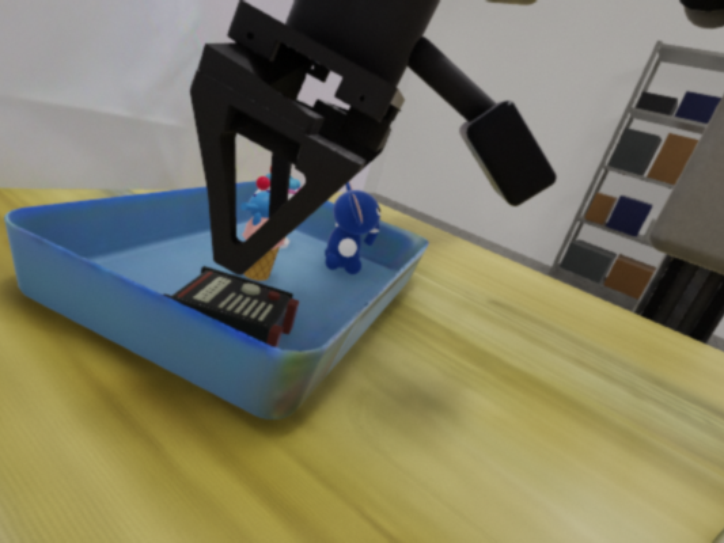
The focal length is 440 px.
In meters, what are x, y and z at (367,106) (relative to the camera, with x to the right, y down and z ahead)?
(0.002, -0.060, 0.160)

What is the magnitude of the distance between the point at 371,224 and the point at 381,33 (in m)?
0.201

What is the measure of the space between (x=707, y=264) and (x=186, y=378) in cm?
62.0

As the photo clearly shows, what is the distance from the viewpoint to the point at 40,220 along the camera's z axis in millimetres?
246

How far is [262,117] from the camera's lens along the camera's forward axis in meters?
0.155

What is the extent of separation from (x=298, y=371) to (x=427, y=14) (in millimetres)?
161

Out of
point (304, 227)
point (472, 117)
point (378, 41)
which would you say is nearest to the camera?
point (378, 41)

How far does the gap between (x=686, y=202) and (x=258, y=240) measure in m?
0.580

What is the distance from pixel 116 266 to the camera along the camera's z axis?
0.288 m

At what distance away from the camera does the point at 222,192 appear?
7.08 inches

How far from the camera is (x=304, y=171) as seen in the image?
0.535 ft

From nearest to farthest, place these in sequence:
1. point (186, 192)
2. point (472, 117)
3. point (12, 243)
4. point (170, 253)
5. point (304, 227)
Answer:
point (472, 117), point (12, 243), point (170, 253), point (186, 192), point (304, 227)

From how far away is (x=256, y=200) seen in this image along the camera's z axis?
31.1 centimetres

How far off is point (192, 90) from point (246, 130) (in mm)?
23

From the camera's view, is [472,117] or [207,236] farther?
[207,236]

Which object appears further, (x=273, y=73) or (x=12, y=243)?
(x=12, y=243)

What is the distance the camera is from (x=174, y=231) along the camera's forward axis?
1.146 ft

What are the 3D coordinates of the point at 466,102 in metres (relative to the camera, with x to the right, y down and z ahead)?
(0.046, -0.075, 0.196)

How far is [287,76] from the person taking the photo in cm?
18.9

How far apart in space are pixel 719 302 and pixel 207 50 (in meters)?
0.755

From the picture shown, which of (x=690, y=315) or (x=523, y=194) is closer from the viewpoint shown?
(x=523, y=194)

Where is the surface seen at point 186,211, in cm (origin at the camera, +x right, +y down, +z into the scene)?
(-14.3, -4.9, 35.7)

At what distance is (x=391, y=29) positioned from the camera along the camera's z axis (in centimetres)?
17.6
